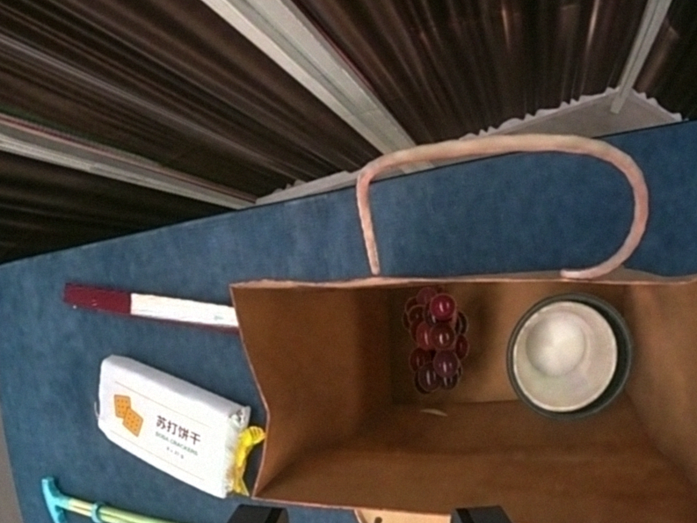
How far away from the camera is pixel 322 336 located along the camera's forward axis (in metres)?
0.319

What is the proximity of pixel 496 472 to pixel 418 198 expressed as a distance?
0.278m

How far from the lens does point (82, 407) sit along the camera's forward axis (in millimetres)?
599

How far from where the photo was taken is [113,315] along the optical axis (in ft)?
1.910

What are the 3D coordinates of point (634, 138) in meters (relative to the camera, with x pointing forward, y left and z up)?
(0.394, -0.251, 0.105)

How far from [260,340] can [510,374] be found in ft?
0.589

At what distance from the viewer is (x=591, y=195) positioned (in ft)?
1.334

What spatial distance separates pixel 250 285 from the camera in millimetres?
219

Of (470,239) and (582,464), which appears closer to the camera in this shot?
(582,464)

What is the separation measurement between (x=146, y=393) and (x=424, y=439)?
30.5cm

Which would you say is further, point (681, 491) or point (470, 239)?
point (470, 239)

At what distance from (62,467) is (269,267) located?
44.7 cm

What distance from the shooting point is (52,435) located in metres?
0.622

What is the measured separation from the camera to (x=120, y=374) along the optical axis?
51.7 centimetres

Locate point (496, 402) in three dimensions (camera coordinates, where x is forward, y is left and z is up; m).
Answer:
(0.420, -0.126, -0.123)

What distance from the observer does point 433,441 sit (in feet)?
1.150

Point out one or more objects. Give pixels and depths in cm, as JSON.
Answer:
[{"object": "dark red grapes", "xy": [434, 330], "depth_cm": 33.5}]

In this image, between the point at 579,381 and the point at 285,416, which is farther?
the point at 579,381
